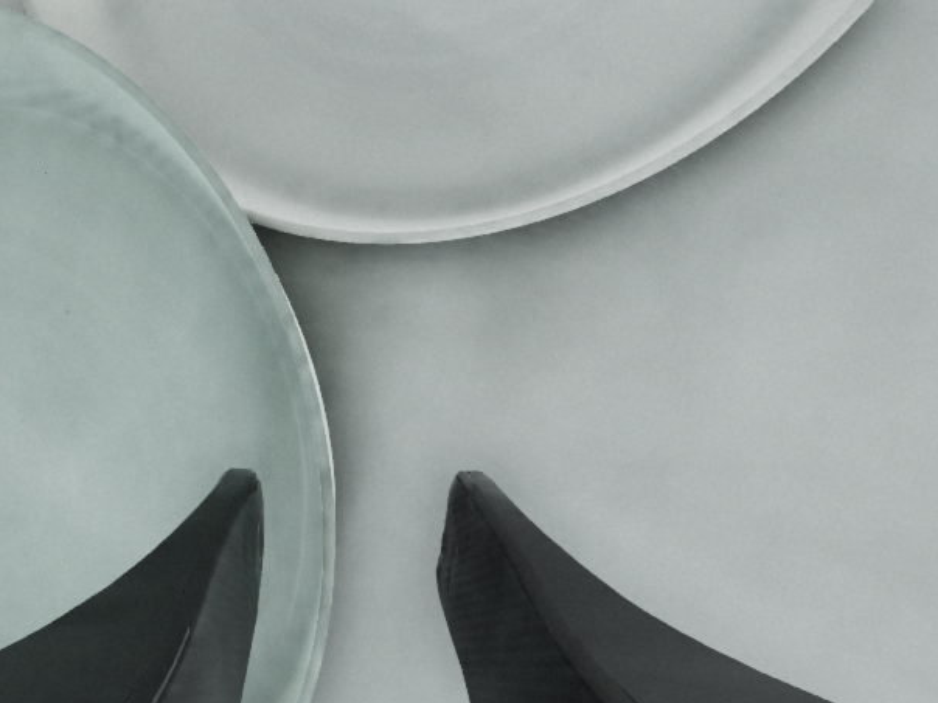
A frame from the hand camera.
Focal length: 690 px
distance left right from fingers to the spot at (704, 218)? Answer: I'd say 6.8 cm right.
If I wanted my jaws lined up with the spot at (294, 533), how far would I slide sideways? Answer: Just about 1.1 cm left.
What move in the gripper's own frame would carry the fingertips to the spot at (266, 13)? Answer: Looks like 1.7 cm left, 7.9 cm up and 8.1 cm forward.
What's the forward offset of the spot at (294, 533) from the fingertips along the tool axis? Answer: 1.2 cm more.
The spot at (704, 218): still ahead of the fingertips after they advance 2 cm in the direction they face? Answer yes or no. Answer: yes
